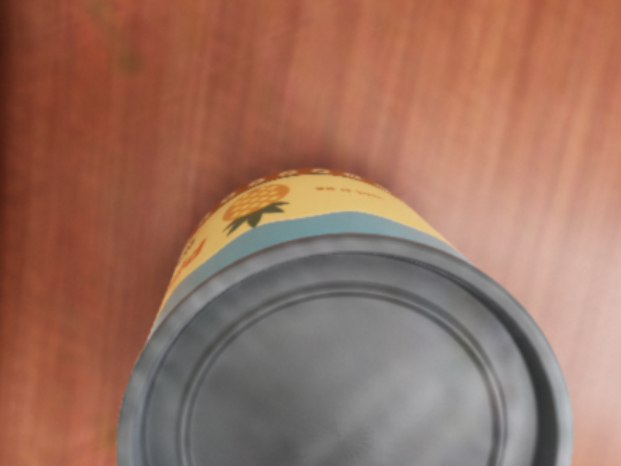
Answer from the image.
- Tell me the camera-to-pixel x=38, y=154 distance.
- 123 mm
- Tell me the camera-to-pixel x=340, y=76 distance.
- 125 mm
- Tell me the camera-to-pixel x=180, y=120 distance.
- 124 mm
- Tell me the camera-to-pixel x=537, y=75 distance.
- 129 mm
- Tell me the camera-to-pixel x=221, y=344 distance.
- 83 mm
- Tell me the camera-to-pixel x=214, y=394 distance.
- 86 mm
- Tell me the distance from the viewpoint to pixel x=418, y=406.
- 89 mm
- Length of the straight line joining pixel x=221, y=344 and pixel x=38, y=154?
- 71 mm
